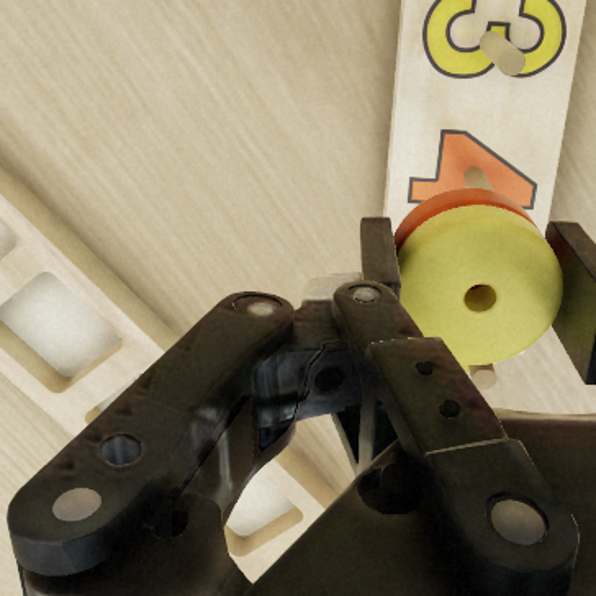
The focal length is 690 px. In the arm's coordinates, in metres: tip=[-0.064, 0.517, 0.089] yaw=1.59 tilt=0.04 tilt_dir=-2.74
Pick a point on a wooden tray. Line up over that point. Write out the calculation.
Wooden tray: pixel (17, 303)
Where the gripper would land: (435, 181)
Offset right in the image ≈ -0.148 m
Offset up in the image ≈ -0.052 m
Image right, in the arm's axes = (cos(yaw), sin(yaw)) = (cos(1.59), sin(1.59)) = (-0.019, 1.000)
Image up, in the arm's axes = (-sin(yaw), cos(yaw)) = (-1.000, -0.019)
Move = offset right * image right + offset up * image up = -0.148 * (-0.019, 1.000) + (-0.052) * (-1.000, -0.019) = (0.055, -0.147) m
Goal = tip + move = (-0.064, 0.517) + (0.055, -0.147) = (-0.009, 0.370) m
Length of the move = sqrt(0.055^2 + (-0.147)^2) = 0.157 m
Lined up already (within 0.02 m)? 0.157 >= 0.02, so no
